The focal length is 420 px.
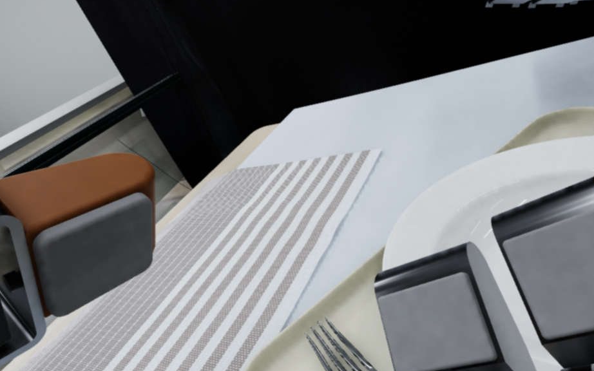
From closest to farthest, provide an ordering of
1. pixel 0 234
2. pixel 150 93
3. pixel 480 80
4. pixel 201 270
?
pixel 0 234, pixel 201 270, pixel 480 80, pixel 150 93

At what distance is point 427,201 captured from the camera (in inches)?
11.90

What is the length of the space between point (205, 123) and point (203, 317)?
135.2cm

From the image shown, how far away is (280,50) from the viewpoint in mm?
1646

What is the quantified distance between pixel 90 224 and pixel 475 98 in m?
0.511

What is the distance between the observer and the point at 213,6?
5.347ft

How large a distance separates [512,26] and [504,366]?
1.509 metres

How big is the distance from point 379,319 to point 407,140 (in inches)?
10.40

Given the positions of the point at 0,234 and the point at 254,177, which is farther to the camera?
the point at 254,177

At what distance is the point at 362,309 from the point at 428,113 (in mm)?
319

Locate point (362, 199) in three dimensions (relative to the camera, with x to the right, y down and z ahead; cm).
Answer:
(6.6, 1.4, 41.8)

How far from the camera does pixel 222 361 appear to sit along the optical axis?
304 millimetres

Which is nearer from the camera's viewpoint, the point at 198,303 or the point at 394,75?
the point at 198,303

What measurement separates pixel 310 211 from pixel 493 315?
33.0cm

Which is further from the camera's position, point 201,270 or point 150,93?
point 150,93

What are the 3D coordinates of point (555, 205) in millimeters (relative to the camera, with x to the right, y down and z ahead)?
(60, 5, 97)

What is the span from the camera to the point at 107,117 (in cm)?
126.6

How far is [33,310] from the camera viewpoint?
83 mm

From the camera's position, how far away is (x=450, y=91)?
21.83 inches

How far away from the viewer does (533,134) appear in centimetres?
38.1

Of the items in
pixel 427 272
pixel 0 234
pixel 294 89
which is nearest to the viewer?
pixel 0 234

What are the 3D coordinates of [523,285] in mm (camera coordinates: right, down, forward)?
(52, 23, 96)

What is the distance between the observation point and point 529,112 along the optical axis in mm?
433
